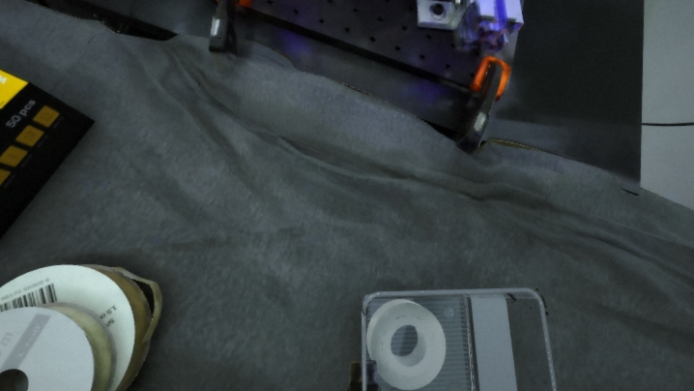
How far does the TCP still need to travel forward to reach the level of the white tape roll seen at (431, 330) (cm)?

3 centimetres.

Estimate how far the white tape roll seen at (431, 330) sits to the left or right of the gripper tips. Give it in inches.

Right: 2 inches.

